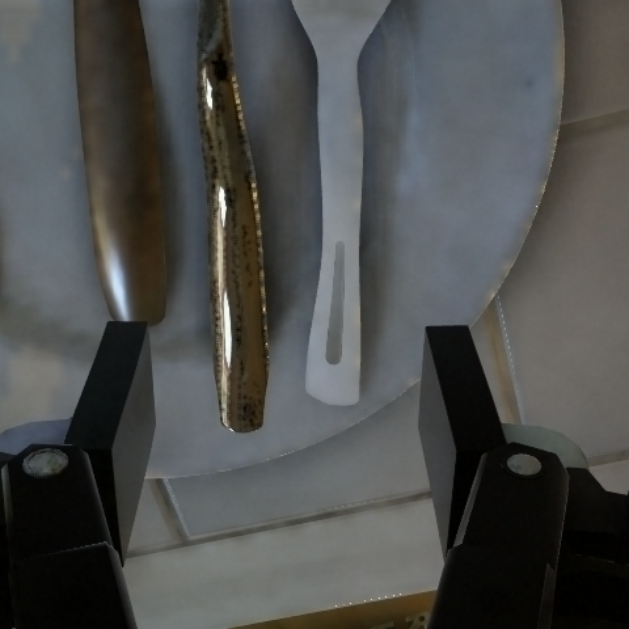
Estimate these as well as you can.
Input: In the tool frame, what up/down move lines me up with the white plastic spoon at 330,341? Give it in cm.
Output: 4 centimeters down
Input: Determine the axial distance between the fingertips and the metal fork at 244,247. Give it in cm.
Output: 7 centimeters
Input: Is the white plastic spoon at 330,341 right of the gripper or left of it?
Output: right
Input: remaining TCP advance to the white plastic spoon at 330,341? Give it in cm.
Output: 7 centimeters
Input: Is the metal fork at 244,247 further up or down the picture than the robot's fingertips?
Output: up
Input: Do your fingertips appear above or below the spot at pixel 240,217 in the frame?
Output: below
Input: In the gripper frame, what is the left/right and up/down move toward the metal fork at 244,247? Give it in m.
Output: 0.01 meters left, 0.01 meters down
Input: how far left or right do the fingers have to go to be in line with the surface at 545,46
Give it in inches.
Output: 2 inches right
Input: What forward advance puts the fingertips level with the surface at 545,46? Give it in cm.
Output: 7 centimeters
